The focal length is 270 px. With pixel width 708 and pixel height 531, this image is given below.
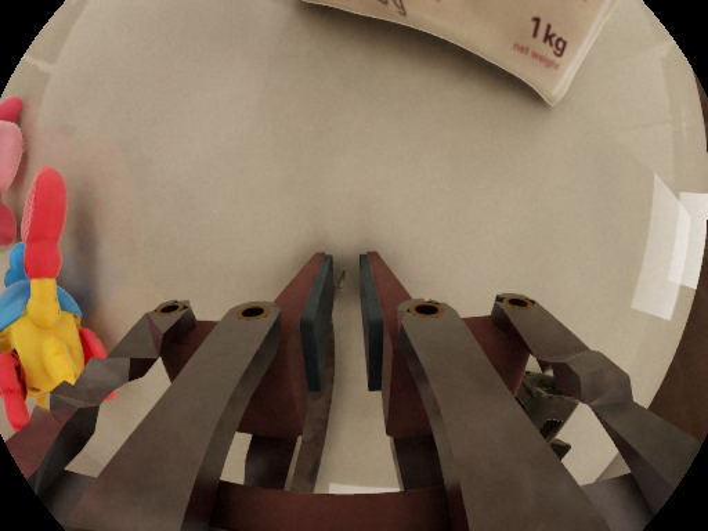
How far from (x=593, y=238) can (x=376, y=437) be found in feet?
0.562

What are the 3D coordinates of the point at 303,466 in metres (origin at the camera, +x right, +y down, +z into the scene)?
(-0.030, 0.121, 0.129)

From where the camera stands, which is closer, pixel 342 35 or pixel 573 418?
pixel 342 35

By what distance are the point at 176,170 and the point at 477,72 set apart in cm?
15.1

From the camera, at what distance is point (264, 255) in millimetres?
112

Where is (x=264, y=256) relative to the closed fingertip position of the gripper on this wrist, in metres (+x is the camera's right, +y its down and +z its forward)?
(-0.036, -0.009, 0.002)

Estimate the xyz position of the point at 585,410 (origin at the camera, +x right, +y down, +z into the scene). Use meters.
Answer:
(0.188, 0.117, 0.139)

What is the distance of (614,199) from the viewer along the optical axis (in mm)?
108

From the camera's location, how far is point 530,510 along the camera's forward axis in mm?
10

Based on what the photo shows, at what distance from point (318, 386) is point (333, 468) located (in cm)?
13.1

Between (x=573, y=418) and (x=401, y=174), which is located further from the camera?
(x=573, y=418)

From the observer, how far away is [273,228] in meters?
0.110

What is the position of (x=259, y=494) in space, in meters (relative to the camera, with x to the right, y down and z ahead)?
(-0.008, 0.020, 0.017)

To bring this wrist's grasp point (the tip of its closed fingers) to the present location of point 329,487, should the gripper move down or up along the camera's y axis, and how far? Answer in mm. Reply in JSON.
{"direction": "down", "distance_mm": 150}

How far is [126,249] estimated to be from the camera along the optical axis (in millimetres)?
111

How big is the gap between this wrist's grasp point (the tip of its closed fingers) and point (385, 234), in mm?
24

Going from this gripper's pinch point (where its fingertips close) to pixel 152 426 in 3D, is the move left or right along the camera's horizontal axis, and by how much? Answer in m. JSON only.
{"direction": "left", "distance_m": 0.016}

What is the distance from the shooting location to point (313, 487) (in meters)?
0.133

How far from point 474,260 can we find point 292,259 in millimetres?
81

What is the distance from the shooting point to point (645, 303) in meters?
0.122

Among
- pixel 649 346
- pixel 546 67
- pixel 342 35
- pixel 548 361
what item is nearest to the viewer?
pixel 548 361

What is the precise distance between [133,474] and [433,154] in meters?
0.124

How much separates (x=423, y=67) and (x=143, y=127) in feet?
0.471

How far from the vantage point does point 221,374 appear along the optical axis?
1.06 inches

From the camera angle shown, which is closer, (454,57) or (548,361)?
(548,361)

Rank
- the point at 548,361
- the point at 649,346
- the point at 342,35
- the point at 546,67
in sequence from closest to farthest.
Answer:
the point at 548,361
the point at 546,67
the point at 342,35
the point at 649,346

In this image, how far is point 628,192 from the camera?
106 mm
